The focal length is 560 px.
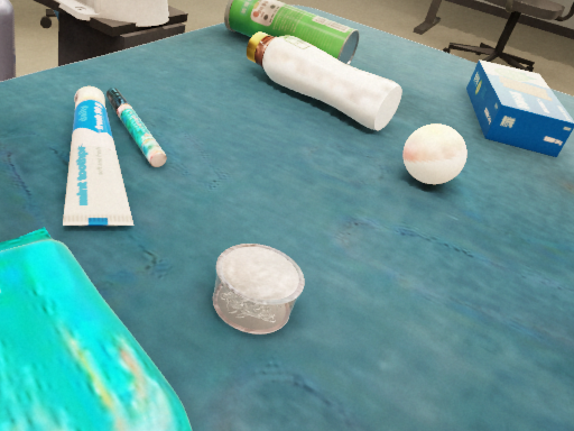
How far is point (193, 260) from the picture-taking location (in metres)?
0.416

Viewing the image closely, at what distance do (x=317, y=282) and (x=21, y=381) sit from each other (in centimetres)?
23.4

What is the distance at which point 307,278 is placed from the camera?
1.420 feet

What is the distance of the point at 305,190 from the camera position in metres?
0.542

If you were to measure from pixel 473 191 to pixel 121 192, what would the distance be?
0.381m

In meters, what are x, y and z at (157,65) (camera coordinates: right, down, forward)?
(-0.170, -0.197, 0.713)

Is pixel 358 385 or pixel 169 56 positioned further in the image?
pixel 169 56

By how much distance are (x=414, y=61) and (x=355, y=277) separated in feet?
2.143

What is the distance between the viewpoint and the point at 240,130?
2.013 ft

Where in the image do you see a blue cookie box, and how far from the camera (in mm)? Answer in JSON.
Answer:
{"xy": [506, 119], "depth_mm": 744}

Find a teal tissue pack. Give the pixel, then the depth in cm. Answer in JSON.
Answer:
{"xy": [58, 429], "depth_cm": 23.8}

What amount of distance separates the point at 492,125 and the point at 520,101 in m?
0.054

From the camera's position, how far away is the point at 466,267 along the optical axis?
0.500 metres

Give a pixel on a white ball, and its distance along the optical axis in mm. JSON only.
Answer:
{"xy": [428, 164], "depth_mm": 577}

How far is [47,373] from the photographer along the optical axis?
25.9 cm

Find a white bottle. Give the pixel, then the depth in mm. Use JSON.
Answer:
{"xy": [296, 54], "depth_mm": 705}

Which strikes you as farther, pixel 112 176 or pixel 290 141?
pixel 290 141

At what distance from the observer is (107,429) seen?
9.67 inches

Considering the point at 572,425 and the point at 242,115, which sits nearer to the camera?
the point at 572,425

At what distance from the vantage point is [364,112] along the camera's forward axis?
2.197ft

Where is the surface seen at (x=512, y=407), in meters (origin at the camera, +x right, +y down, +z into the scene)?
(0.144, 0.124, 0.379)
